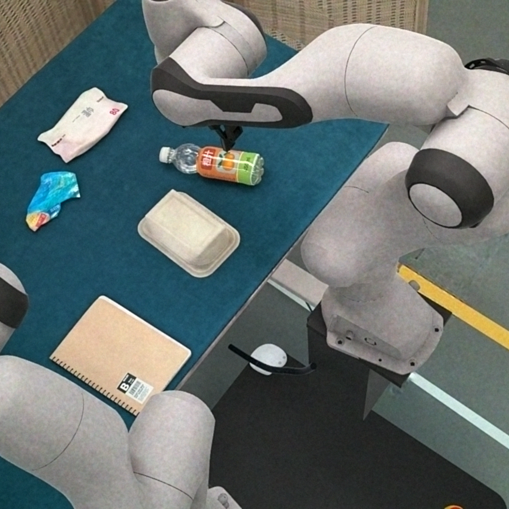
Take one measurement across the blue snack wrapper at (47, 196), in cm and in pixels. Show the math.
Physical size: about 12.3 cm
Opposite edges: (27, 214), (75, 174)
Apparent size = sqrt((75 - 27)^2 + (214 - 174)^2) = 62 px
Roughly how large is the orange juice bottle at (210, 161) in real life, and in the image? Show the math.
Physical size: about 19.6 cm
Opposite edges: (166, 155), (263, 170)
Apparent size = sqrt((263 - 166)^2 + (170 - 155)^2) = 98 px
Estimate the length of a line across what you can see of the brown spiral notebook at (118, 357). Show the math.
Physical size: about 15.1 cm
Opposite edges: (97, 390), (143, 320)
Apparent size = sqrt((143 - 97)^2 + (390 - 320)^2) = 84 px
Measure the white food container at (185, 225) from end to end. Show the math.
Physical size: about 17.0 cm
Opposite edges: (154, 206), (224, 260)
Apparent size = sqrt((224 - 154)^2 + (260 - 206)^2) = 88 px
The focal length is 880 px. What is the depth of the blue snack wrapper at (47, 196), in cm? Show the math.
Distance = focal length * physical size / apparent size = 880 * 12.3 / 62 = 174.6 cm
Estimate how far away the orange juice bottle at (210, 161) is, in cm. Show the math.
Distance = focal length * physical size / apparent size = 880 * 19.6 / 98 = 176.0 cm
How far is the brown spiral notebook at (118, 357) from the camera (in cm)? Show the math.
Distance = focal length * physical size / apparent size = 880 * 15.1 / 84 = 158.2 cm
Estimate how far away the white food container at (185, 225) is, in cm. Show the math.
Distance = focal length * physical size / apparent size = 880 * 17.0 / 88 = 170.0 cm
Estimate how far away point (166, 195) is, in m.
1.692
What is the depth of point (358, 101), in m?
1.002
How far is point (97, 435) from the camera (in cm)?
99.7
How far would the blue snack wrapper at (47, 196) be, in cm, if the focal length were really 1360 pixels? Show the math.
Distance = focal length * physical size / apparent size = 1360 * 12.3 / 62 = 269.8 cm
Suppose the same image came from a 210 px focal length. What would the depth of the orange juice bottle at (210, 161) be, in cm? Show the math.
Distance = focal length * physical size / apparent size = 210 * 19.6 / 98 = 42.0 cm
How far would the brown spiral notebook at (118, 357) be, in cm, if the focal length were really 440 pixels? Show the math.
Distance = focal length * physical size / apparent size = 440 * 15.1 / 84 = 79.1 cm
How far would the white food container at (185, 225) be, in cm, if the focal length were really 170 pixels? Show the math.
Distance = focal length * physical size / apparent size = 170 * 17.0 / 88 = 32.8 cm
